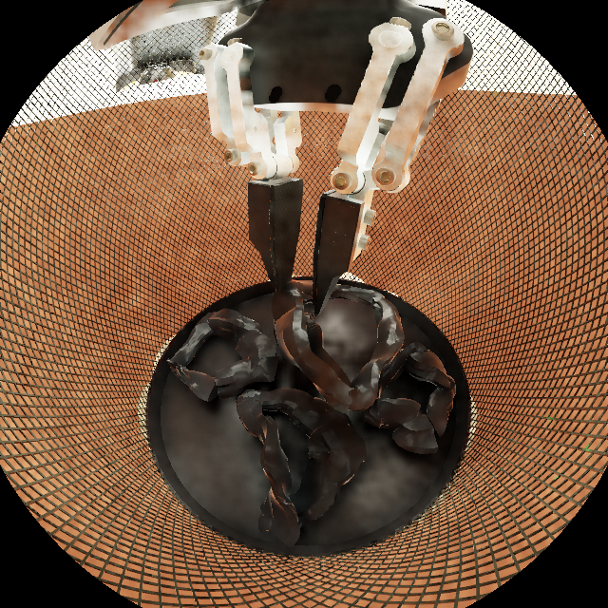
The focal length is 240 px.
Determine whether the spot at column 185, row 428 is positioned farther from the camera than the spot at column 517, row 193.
yes

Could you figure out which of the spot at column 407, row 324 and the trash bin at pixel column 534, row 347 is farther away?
the spot at column 407, row 324

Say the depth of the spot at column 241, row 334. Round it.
14 centimeters

